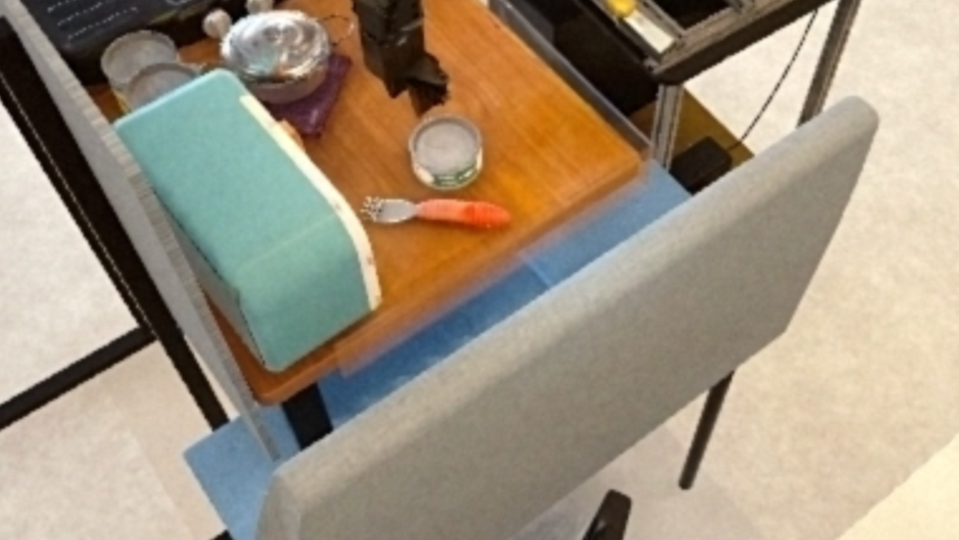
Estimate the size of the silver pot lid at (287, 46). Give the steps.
Physical span ≈ 9.5 cm
Edges: (222, 46), (324, 46)
Span in pixels = 324 - 222 = 102 px
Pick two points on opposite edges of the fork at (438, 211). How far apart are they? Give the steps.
Physical span ≈ 12.8 cm
Edges: (371, 208), (509, 215)
Span in pixels = √((509 - 371)² + (215 - 208)²) = 138 px
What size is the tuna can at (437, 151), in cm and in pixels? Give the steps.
Physical span ≈ 6.6 cm
Edges: (411, 151), (481, 151)
Span in pixels = 481 - 411 = 70 px
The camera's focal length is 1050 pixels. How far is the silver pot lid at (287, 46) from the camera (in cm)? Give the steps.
Distance = focal length · physical span / span in pixels = 1050 · 9.5 / 102 = 97.8 cm
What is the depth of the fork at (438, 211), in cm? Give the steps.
Distance = focal length · physical span / span in pixels = 1050 · 12.8 / 138 = 97.4 cm
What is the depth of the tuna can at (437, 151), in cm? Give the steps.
Distance = focal length · physical span / span in pixels = 1050 · 6.6 / 70 = 99.0 cm
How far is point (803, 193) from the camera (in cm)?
88.7
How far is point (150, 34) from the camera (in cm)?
99.7
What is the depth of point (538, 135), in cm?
101.0
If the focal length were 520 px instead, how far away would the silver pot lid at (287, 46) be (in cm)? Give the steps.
Distance = focal length · physical span / span in pixels = 520 · 9.5 / 102 = 48.4 cm
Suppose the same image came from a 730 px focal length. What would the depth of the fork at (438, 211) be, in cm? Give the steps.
Distance = focal length · physical span / span in pixels = 730 · 12.8 / 138 = 67.7 cm
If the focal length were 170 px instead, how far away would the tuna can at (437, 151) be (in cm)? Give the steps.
Distance = focal length · physical span / span in pixels = 170 · 6.6 / 70 = 16.0 cm
